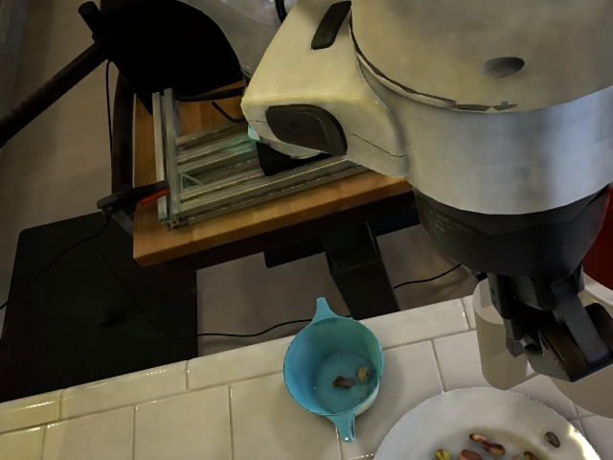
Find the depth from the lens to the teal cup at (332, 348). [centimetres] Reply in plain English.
I'd estimate 65.2 centimetres.
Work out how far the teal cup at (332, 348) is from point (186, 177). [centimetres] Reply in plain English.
Close to 43.8 centimetres.
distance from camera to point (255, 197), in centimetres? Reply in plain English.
It's roughly 94.2 centimetres from the lens.
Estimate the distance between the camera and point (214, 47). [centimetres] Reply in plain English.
It's roughly 103.2 centimetres from the lens.
